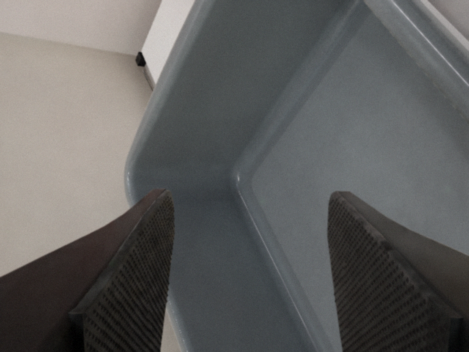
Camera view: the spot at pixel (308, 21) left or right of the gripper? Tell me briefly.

The spot at pixel (308, 21)? right.

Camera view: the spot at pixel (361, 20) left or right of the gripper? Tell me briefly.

The spot at pixel (361, 20)? right.

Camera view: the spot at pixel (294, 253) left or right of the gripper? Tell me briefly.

The spot at pixel (294, 253)? right.

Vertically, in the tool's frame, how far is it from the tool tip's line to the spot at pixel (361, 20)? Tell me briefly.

0.085 m up relative to the gripper axis.

